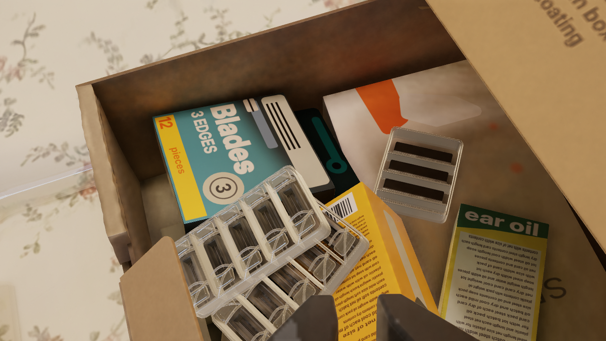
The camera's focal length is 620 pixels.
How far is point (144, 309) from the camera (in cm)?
26.0
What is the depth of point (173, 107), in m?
0.363
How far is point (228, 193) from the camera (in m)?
0.323
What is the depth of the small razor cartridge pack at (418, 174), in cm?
34.6
